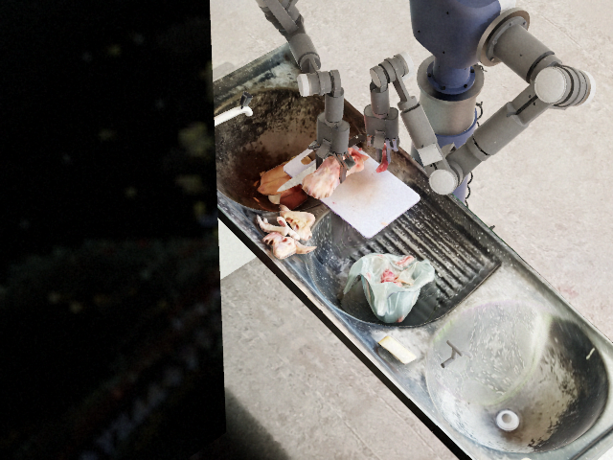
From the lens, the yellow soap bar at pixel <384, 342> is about 4.14 meters away.
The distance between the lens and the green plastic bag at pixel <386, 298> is 4.26 meters.
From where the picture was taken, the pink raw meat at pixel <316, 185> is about 4.37 meters away.
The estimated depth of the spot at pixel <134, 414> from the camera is 4.51 meters.
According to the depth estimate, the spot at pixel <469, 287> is 4.33 meters from the camera.
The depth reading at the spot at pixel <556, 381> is 4.26 meters.
